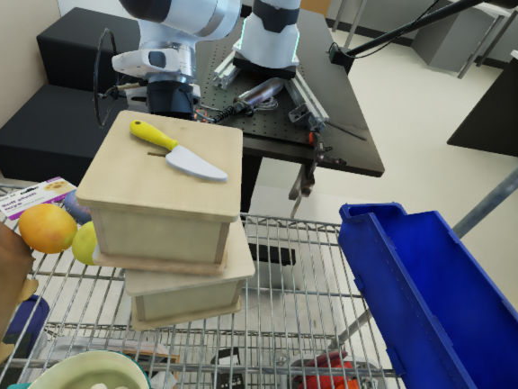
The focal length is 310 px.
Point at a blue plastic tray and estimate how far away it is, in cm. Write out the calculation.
Position in the image: (465, 347)
Endpoints: (386, 352), (488, 274)
Span in pixels = sqrt((488 - 386)**2 + (352 - 274)**2) = 128 px
True span ~ 18.0 cm
Distance from the camera = focal length * true span / span in pixels = 310 * 18.0 / 128 = 43.6 cm
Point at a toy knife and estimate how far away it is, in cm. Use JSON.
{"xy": [193, 162], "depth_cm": 33.2}
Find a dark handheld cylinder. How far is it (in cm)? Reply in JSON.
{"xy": [270, 85], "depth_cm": 80.3}
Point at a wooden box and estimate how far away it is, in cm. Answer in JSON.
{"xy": [165, 298], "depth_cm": 38.9}
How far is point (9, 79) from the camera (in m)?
1.372
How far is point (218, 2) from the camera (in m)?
0.424
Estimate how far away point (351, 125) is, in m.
0.854
